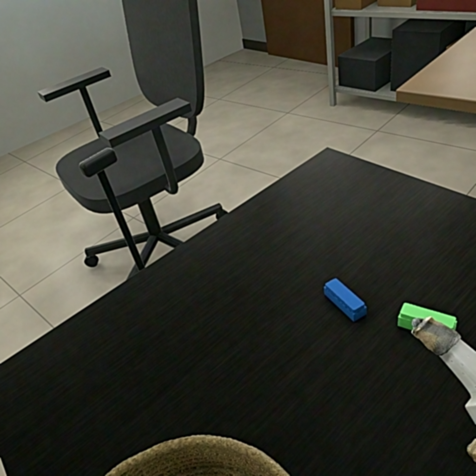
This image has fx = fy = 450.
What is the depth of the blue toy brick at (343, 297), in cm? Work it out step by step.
Physical size ≈ 5.8 cm
Opposite edges: (327, 282), (362, 316)
Size in pixels = sqrt((362 - 327)^2 + (316 - 282)^2) = 49 px
Distance = focal length * physical size / size in pixels = 450 * 5.8 / 49 = 53.3 cm
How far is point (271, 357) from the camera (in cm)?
50.6
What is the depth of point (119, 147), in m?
1.65
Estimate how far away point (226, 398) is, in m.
0.48
